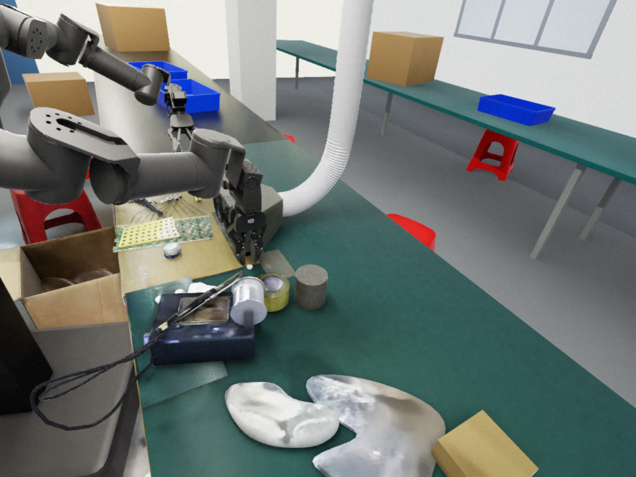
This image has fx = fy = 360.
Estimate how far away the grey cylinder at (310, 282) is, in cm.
88.0
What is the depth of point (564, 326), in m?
1.936
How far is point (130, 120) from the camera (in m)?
1.926
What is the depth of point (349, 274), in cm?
98.9
